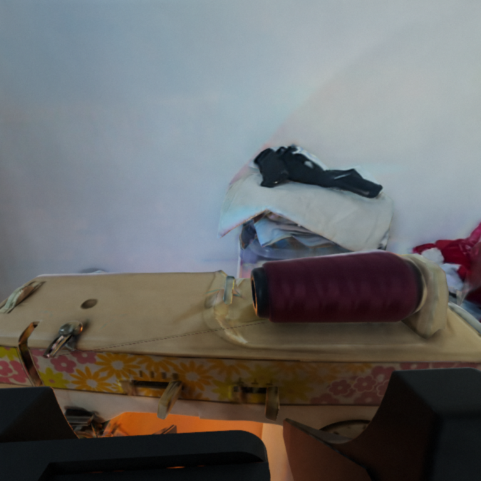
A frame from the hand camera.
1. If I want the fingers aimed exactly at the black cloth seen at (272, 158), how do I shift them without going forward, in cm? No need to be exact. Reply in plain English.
Aiming the tool tip at the black cloth seen at (272, 158) without moving forward requires 8 cm right and 19 cm up.
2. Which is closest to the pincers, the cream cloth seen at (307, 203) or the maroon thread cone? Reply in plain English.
Considering the cream cloth seen at (307, 203) and the maroon thread cone, the one nearest the gripper tips turns out to be the maroon thread cone.
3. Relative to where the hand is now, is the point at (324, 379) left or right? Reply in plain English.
To line up with the point at (324, 379), the gripper must shift right.
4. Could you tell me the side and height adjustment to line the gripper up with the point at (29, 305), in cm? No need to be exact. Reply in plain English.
To aim the arm at the point at (29, 305), jog it 14 cm left and 5 cm up.
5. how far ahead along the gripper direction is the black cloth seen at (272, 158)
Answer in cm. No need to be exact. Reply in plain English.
Looking down the gripper's axis, the fingertips are behind the black cloth seen at (272, 158) by 34 cm.
